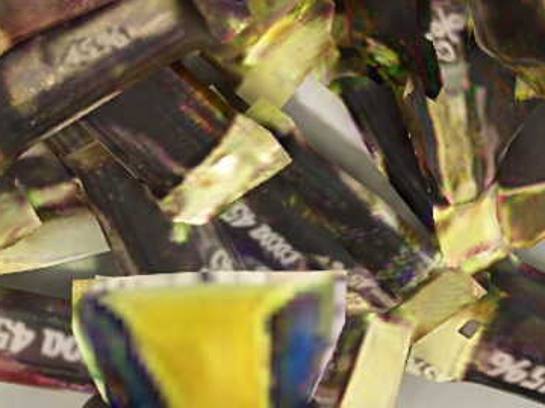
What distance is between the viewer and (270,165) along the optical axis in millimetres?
187

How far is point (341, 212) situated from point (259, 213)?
0.017m

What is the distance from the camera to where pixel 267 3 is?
182 mm

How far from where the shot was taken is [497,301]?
0.216 metres

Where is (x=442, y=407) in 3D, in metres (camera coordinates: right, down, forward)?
(0.039, 0.046, 0.229)

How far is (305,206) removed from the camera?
0.200 metres

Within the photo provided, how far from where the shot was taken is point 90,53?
16.9cm

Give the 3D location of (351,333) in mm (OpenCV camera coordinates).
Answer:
(17, 27, 211)

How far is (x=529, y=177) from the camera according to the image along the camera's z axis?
199 millimetres

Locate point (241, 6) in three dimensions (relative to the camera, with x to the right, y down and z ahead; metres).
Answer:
(-0.006, -0.036, 0.176)

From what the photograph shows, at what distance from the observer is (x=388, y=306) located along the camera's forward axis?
0.212m

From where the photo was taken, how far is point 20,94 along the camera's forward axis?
0.168m

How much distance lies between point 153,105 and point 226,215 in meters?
0.031

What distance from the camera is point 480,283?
0.216 m
